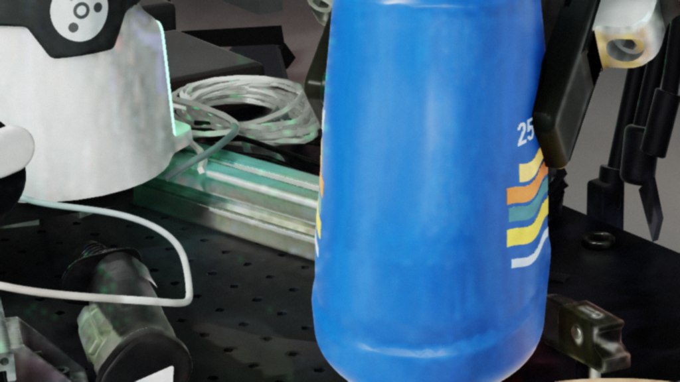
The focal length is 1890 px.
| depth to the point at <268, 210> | 45.9in |
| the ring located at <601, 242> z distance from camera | 46.9in |
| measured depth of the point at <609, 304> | 43.8in |
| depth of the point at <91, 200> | 45.2in |
